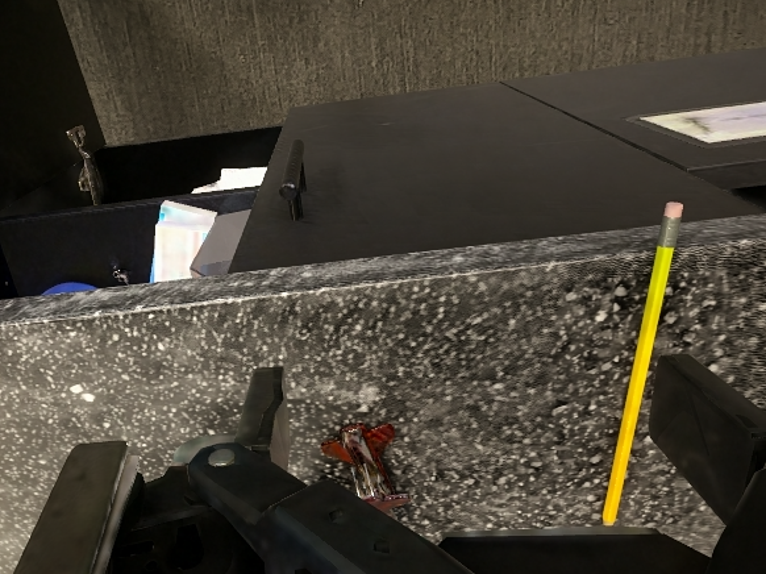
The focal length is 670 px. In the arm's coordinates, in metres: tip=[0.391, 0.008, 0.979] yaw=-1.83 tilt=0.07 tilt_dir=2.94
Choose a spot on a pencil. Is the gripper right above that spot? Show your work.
Pencil: pixel (658, 285)
Spot straight below the gripper: (350, 63)
Offset right in the picture: about 0.117 m
Offset up in the picture: about -0.037 m
Picture right, in the arm's axes = (cos(yaw), sin(yaw)) = (cos(-1.83), sin(-1.83)) = (-0.256, -0.967)
Picture up, in the arm's axes = (-sin(yaw), cos(yaw)) = (0.967, -0.256)
Move = offset right * picture right + offset up * picture up = 0.117 * (-0.256, -0.967) + (-0.037) * (0.967, -0.256) = (-0.066, -0.104) m
Goal = tip + move = (0.391, 0.008) + (-0.066, -0.104) = (0.325, -0.096) m
Length of the move = sqrt((-0.066)^2 + (-0.104)^2) = 0.123 m
Lined up (within 0.02 m)? 0.123 >= 0.02, so no
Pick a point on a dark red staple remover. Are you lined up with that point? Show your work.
Dark red staple remover: pixel (361, 445)
Spot straight below the gripper: (350, 63)
Offset right in the picture: about -0.023 m
Offset up in the picture: about -0.122 m
Picture right, in the arm's axes = (cos(yaw), sin(yaw)) = (cos(-1.83), sin(-1.83)) = (-0.256, -0.967)
Picture up, in the arm's axes = (-sin(yaw), cos(yaw)) = (0.967, -0.256)
Move = offset right * picture right + offset up * picture up = -0.023 * (-0.256, -0.967) + (-0.122) * (0.967, -0.256) = (-0.112, 0.053) m
Goal = tip + move = (0.391, 0.008) + (-0.112, 0.053) = (0.279, 0.061) m
Length of the move = sqrt((-0.112)^2 + 0.053^2) = 0.124 m
Lined up (within 0.02 m)? 0.124 >= 0.02, so no
